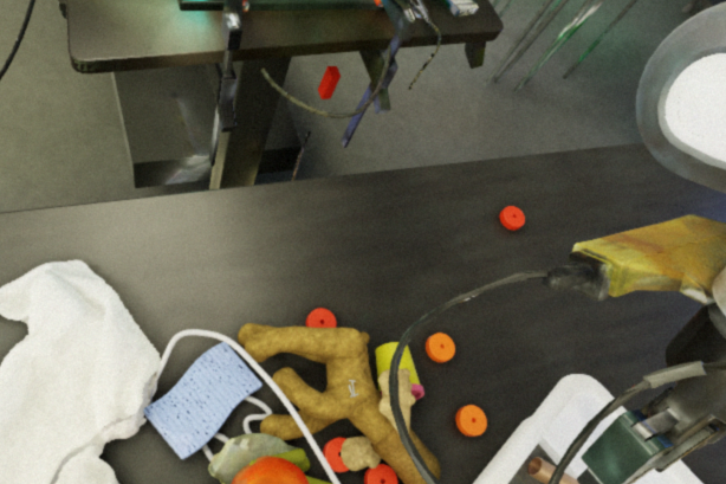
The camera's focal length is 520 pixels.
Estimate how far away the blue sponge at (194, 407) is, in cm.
50.1
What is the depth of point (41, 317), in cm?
50.4
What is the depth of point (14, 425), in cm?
46.0
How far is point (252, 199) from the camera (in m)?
0.641
